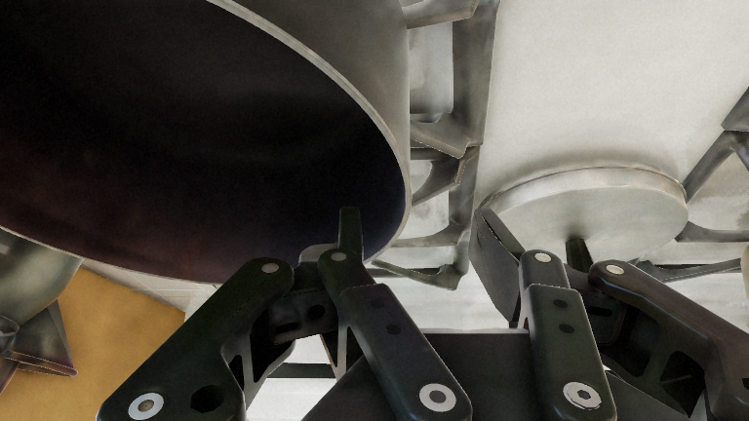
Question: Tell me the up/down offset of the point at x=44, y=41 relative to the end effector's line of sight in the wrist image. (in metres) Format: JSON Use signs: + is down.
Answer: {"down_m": -0.065}

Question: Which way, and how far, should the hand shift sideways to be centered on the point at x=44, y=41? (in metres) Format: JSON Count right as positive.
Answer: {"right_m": -0.165}

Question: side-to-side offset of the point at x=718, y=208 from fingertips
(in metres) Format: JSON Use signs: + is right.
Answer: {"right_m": 0.289}

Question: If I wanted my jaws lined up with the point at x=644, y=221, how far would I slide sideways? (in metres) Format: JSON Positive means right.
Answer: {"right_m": 0.190}

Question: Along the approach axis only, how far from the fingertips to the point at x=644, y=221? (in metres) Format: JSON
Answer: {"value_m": 0.127}

